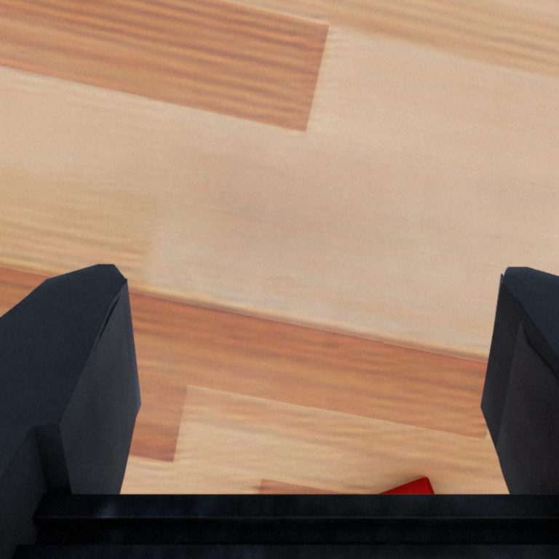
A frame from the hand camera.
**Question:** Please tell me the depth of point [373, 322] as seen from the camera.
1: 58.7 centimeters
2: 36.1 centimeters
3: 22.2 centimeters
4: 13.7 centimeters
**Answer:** 3

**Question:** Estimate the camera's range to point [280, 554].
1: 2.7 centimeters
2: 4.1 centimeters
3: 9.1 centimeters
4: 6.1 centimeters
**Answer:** 4

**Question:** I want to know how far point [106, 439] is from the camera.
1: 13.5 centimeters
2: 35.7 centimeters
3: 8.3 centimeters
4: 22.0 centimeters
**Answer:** 3

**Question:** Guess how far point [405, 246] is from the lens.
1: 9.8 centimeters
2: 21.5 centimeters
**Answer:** 2

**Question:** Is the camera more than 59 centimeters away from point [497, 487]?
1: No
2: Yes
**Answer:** 1

